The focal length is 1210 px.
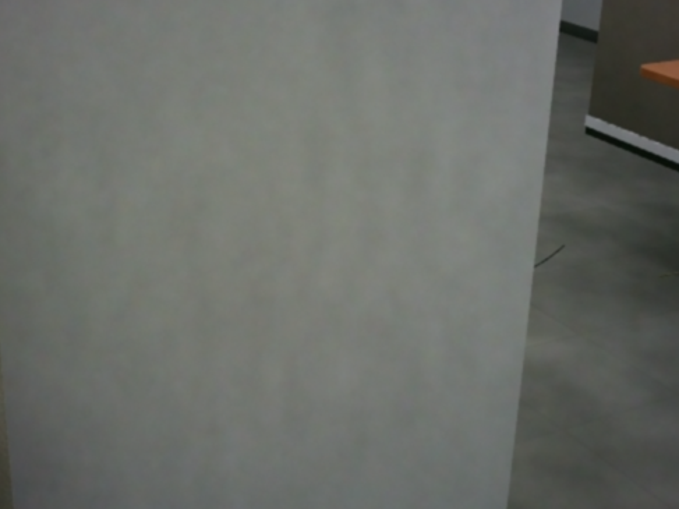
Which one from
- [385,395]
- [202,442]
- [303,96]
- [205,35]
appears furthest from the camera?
[385,395]

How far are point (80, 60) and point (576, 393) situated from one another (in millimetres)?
2132

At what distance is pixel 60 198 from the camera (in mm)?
2032

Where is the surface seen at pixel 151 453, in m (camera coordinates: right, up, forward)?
(-0.362, -0.384, 2.315)

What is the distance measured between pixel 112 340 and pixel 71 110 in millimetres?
440

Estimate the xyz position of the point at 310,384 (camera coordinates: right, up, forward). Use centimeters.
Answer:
(-5.9, -26.2, 243.6)

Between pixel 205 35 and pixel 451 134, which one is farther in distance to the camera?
pixel 451 134

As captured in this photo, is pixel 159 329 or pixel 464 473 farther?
pixel 464 473

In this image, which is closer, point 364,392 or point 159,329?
point 159,329

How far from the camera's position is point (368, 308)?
243.3 cm

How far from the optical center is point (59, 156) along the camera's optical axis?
200.4 cm

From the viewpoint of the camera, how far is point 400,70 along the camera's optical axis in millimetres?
2263

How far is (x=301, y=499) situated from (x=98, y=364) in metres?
0.60

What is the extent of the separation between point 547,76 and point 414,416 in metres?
0.77

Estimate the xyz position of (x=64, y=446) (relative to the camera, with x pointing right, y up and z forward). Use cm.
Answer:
(-50.7, -35.5, 221.6)

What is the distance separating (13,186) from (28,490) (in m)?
0.59

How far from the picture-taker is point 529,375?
12.164ft

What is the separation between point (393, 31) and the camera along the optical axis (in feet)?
7.30

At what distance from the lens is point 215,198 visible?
217.3 centimetres

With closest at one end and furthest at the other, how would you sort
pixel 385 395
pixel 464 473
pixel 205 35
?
pixel 205 35 < pixel 385 395 < pixel 464 473

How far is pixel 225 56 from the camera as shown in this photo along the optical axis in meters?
2.08

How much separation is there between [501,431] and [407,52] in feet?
3.12

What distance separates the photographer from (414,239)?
7.948 ft
